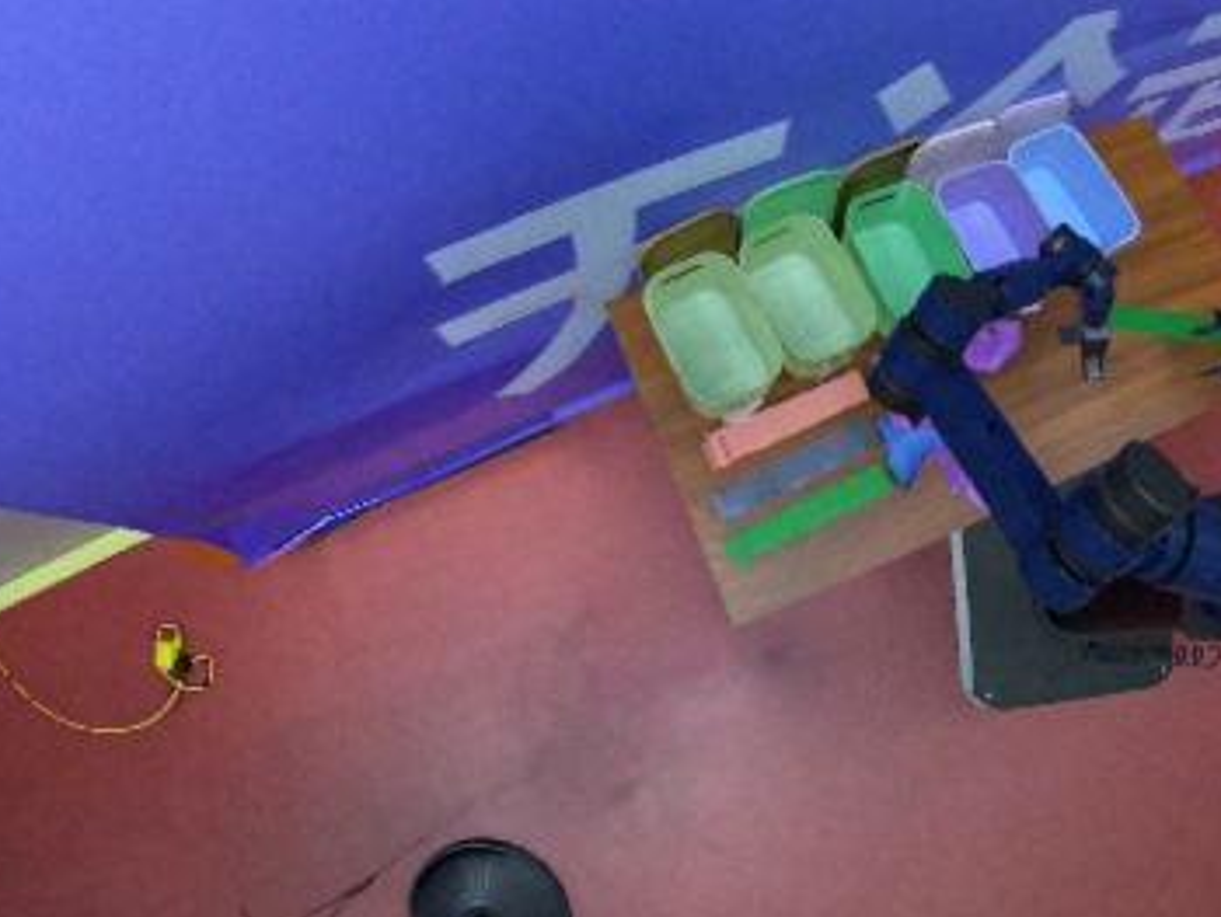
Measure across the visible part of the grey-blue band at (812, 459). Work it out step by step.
True size ~ 29.4 cm
Edge pixels: (715, 508), (871, 430)
Apparent size = sqrt((871 - 715)**2 + (508 - 430)**2) = 174 px
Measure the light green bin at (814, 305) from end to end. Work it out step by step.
True size ~ 25.6 cm
Edge pixels: (773, 223), (842, 362)
Apparent size = sqrt((842 - 773)**2 + (362 - 223)**2) = 155 px
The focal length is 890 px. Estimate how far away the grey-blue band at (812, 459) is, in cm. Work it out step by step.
Depth = focal length * true size / apparent size = 890 * 29.4 / 174 = 150.4 cm
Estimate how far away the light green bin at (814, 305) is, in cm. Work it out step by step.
Depth = focal length * true size / apparent size = 890 * 25.6 / 155 = 147.0 cm
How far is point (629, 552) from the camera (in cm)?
217.6
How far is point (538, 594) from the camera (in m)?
2.162
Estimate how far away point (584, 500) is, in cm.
220.7
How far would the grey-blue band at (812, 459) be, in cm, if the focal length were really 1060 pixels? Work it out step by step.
Depth = focal length * true size / apparent size = 1060 * 29.4 / 174 = 179.1 cm
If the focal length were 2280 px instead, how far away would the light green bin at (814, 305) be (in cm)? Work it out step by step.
Depth = focal length * true size / apparent size = 2280 * 25.6 / 155 = 376.6 cm
